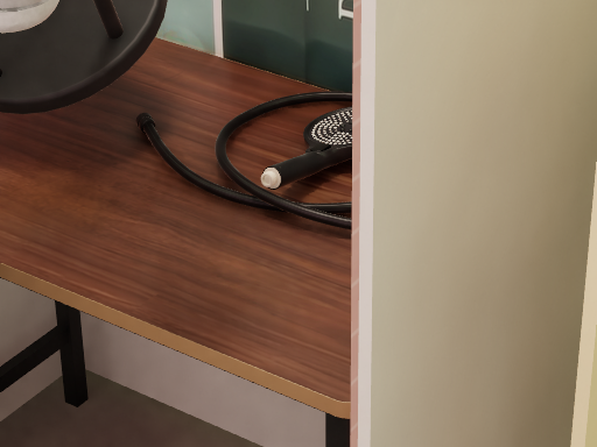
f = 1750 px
| front-most of the surface at (295, 432), the black shower hose located at (281, 204) | the black shower hose located at (281, 204) |
| the surface at (449, 77) depth (from camera) | 5.5 feet |
| the surface at (111, 171) camera distance | 7.5 feet |
| dist the surface at (295, 432) to the black shower hose located at (281, 204) | 2.7 feet |
| measured depth of the surface at (118, 171) | 7.5 feet |
